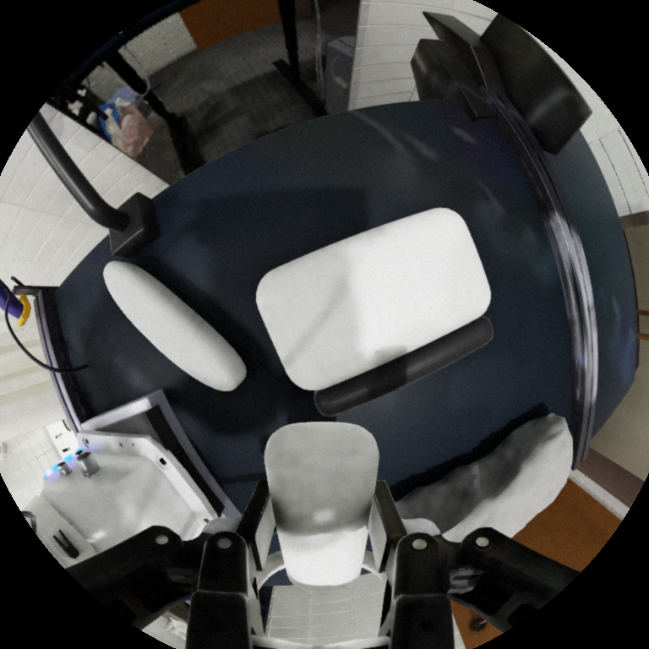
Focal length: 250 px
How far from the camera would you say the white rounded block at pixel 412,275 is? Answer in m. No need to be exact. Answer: It's roughly 0.15 meters from the lens.
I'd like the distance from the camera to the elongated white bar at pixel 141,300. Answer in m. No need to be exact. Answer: I'd say 0.17 meters.
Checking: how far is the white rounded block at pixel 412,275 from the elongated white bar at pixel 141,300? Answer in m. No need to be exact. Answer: 0.21 meters or so.
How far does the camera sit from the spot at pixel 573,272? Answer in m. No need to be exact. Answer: I'd say 0.17 meters.
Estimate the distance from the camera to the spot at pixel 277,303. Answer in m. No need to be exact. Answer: 0.15 meters or so.
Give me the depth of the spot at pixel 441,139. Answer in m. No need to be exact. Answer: 0.19 meters, roughly.
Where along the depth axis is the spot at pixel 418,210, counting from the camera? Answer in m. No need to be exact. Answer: The camera is 0.20 meters from the spot at pixel 418,210.
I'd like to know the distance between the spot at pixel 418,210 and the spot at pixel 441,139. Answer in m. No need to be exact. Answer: About 0.10 meters.
